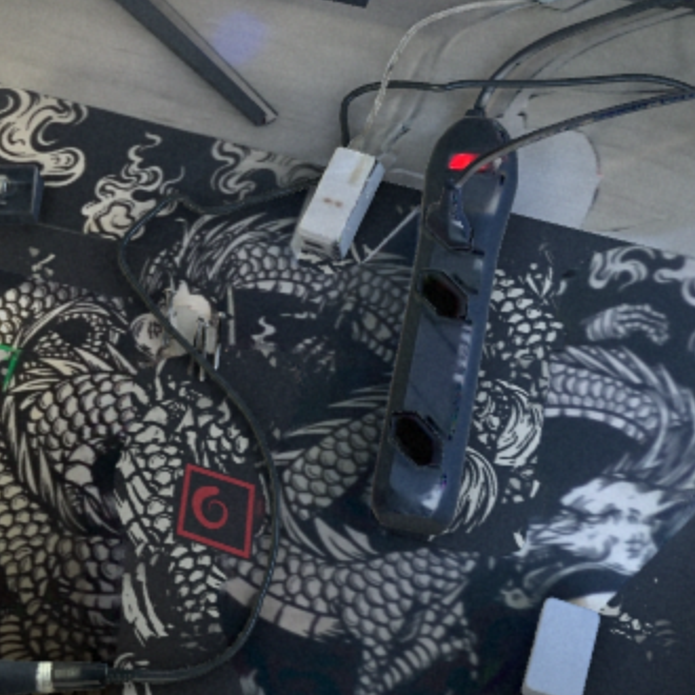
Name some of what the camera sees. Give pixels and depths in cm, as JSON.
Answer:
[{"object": "black power strip", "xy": [415, 415], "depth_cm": 65.4}, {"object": "soldering iron cord", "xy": [133, 281], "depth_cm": 73.4}]

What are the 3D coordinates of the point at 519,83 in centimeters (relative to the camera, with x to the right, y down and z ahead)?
(10.7, -16.4, 76.3)

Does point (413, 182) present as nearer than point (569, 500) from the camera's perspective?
No

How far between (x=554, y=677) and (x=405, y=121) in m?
0.36

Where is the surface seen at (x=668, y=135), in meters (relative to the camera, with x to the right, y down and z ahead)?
(0.202, -0.133, 0.772)

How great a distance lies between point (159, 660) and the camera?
65.0 centimetres

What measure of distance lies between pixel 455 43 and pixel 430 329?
0.778 ft

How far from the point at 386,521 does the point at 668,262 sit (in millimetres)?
231

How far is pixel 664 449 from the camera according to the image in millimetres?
682

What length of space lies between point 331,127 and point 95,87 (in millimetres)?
161

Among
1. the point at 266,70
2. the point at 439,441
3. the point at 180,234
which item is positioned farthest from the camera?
the point at 266,70

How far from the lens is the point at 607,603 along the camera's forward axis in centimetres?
64.9

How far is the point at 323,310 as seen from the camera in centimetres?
73.0

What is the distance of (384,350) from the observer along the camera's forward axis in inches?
28.23

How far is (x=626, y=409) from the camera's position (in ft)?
2.27

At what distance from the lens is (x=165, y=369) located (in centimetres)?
72.0

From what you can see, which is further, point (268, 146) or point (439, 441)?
point (268, 146)

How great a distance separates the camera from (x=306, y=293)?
73.6cm
